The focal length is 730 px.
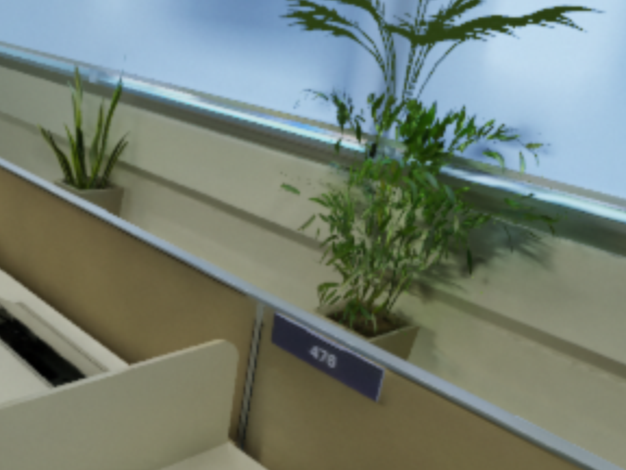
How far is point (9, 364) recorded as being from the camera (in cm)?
137.4

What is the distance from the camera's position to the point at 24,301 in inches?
65.57

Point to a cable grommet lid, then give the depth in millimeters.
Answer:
(14, 312), 1502 millimeters

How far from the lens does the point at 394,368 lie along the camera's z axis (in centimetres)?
104.1

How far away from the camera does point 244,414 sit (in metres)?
1.268

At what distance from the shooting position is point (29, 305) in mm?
1647

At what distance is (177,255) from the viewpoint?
4.433 feet
